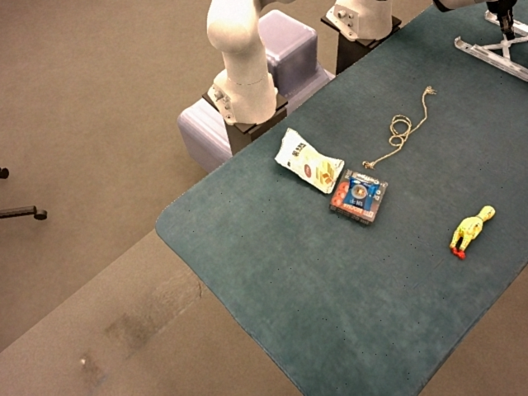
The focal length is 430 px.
Input: What's the minimum gripper opening that fits around the printed box in metres?
Output: 0.110
Input: depth of the beige string
(in metres)
Output: 1.159
Input: How do the yellow rubber chicken and the white folding laptop stand compare, which is closer to the camera?
Output: yellow rubber chicken
